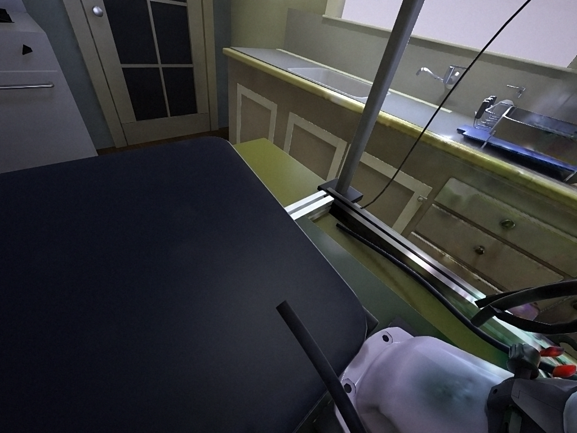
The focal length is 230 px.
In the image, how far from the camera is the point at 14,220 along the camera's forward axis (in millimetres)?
212

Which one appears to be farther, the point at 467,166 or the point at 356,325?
the point at 467,166

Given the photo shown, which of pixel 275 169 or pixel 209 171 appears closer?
pixel 209 171

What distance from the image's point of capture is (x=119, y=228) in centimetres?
22.4

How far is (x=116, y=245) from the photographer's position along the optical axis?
21.0cm

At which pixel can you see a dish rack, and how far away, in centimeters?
(520, 128), 75.5 centimeters

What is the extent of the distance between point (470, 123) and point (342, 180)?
3.132 ft

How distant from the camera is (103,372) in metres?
0.144

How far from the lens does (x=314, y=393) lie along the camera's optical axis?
6.03 inches

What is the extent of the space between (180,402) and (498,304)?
9.71 inches

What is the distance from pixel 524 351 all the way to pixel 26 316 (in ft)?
1.185

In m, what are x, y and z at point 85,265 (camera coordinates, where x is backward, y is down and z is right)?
(-0.192, 0.041, -0.166)

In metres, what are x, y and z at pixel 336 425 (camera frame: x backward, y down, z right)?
(-0.226, 0.203, 0.046)

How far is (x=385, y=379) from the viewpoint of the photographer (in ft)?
0.712

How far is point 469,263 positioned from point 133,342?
1.174m

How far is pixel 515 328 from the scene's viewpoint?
35.2 centimetres

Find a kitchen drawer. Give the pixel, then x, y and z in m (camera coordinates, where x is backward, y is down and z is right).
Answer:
[498,212], at (-0.823, -0.015, 0.743)

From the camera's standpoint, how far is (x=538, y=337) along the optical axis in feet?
1.135

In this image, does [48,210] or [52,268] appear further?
[48,210]
